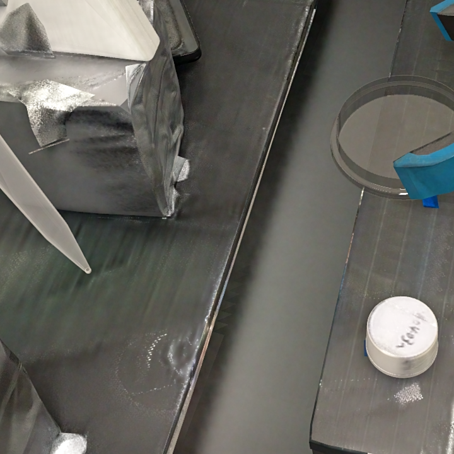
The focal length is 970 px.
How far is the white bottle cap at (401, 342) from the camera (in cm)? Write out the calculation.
Real size ≈ 4.5 cm
Edges: (401, 296), (401, 377)
Size in pixels = 377 − 296 = 81 px
Depth = focal length × real size / size in pixels = 970 × 4.5 / 81 = 53.9 cm
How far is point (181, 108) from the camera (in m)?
0.66
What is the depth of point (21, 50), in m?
0.55
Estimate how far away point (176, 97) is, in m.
0.64
